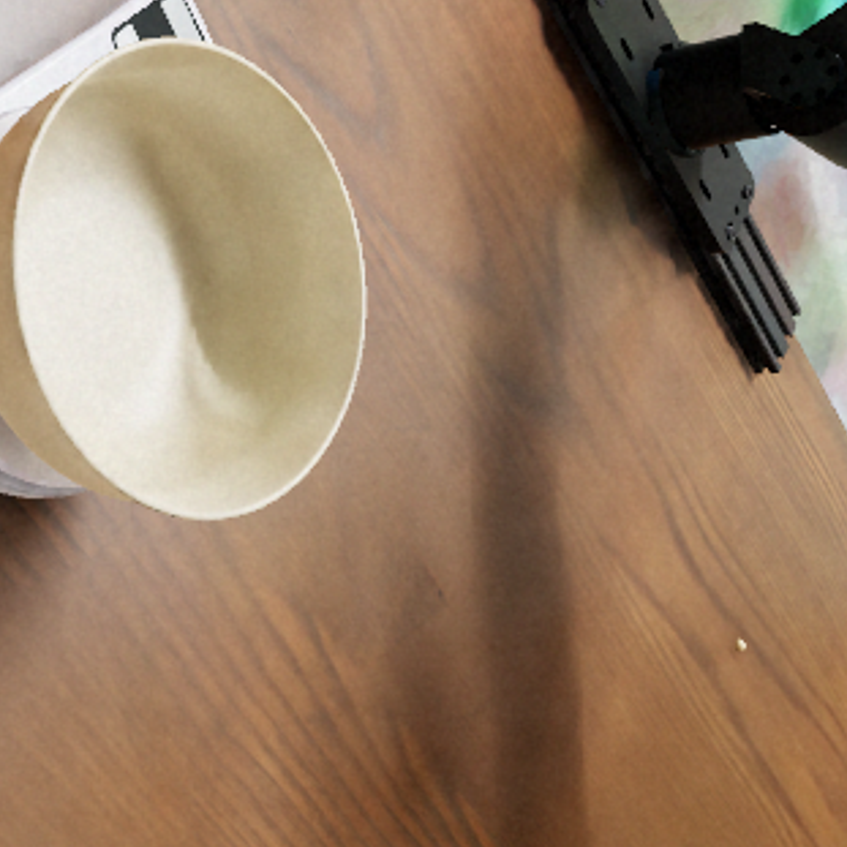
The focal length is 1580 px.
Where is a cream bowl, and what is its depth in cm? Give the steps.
Pixel: (132, 360)
Endpoints: (160, 38), (160, 511)
Size in pixels = 511 - 38 = 473 px
Physical size ≈ 16.5 cm
Depth = focal length × physical size / size in pixels = 1580 × 16.5 / 473 = 55.1 cm
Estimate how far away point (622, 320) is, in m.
0.937
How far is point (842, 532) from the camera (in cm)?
112.3
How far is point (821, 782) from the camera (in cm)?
106.1
